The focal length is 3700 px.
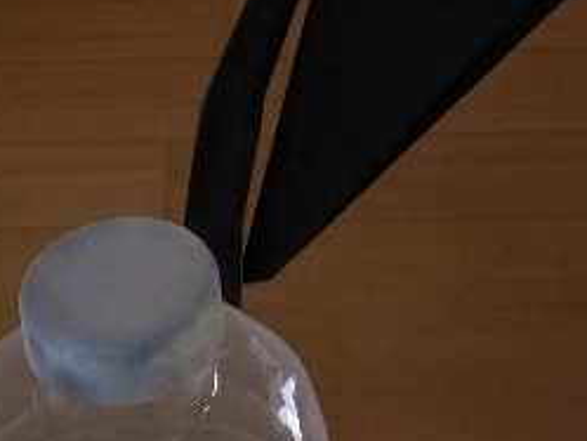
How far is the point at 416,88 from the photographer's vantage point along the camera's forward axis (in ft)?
2.463

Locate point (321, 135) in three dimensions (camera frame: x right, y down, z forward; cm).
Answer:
(0.6, -1.7, 75.4)

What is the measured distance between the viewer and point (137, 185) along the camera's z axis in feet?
5.715

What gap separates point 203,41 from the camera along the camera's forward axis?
5.942 ft

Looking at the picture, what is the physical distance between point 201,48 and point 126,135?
0.227 feet

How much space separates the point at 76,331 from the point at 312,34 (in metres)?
0.219

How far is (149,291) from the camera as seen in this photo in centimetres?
55.4

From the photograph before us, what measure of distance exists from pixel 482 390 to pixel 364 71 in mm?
895

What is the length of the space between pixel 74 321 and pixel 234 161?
0.203 meters

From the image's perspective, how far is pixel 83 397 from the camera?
1.813 feet

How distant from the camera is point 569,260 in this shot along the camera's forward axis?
1694 mm

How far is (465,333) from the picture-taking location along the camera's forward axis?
166.5 centimetres

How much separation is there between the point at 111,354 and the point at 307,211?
209mm

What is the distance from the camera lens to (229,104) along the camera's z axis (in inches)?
29.58

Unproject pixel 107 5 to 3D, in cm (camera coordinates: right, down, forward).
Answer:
(-9.2, -10.6, 183.3)

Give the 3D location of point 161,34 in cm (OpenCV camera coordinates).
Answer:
(-6.5, -9.1, 181.6)

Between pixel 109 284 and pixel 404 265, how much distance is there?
1.144 m

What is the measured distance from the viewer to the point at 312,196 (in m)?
0.752
